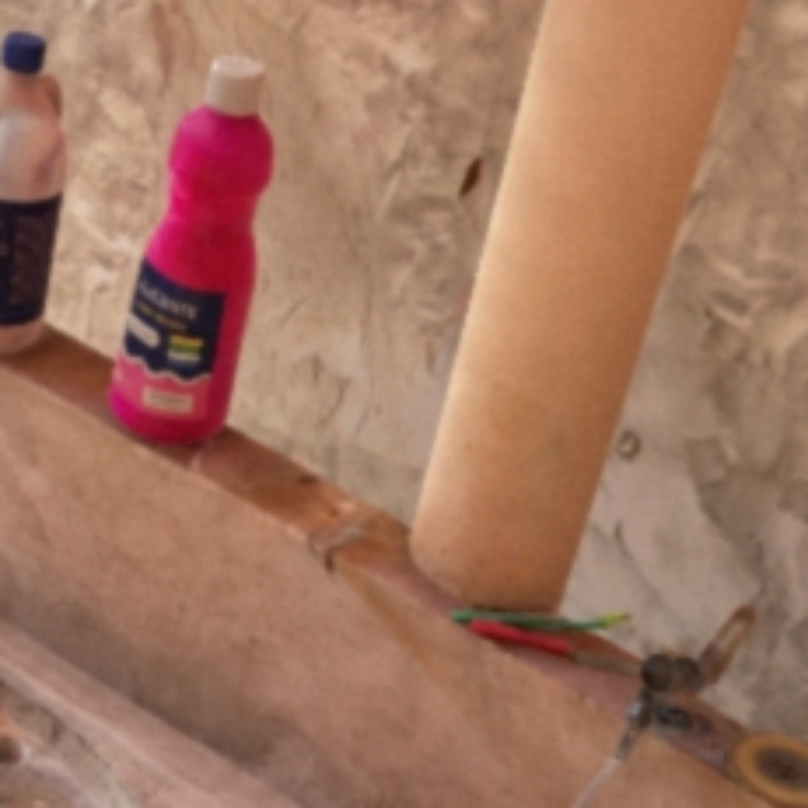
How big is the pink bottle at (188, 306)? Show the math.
Actual span ≈ 28.9 cm
Endpoints: (160, 443), (228, 115)
Span in pixels = sqrt((228 - 160)^2 + (443 - 115)^2) = 335 px
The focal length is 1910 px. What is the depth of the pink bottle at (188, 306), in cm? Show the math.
Distance from the camera = focal length * actual span / span in pixels = 1910 * 28.9 / 335 = 164.8 cm
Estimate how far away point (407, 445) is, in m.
2.184
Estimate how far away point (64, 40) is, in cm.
230.9
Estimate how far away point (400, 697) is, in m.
1.604
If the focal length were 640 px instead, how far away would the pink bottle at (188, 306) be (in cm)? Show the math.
Distance from the camera = focal length * actual span / span in pixels = 640 * 28.9 / 335 = 55.2 cm
